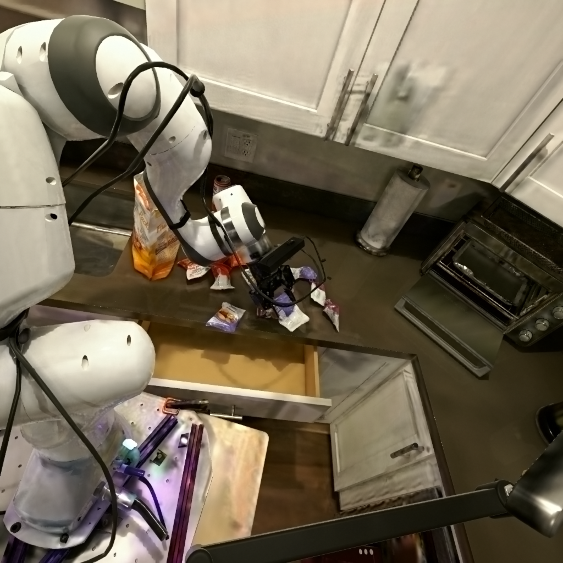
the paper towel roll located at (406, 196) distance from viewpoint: 108.6 cm
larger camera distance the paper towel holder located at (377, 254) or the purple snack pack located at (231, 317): the paper towel holder
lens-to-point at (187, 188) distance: 54.1 cm
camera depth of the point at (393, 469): 105.4 cm
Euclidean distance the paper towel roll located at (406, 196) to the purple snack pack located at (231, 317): 70.7 cm
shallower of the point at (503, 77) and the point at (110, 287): the point at (503, 77)
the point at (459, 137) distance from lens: 80.7 cm
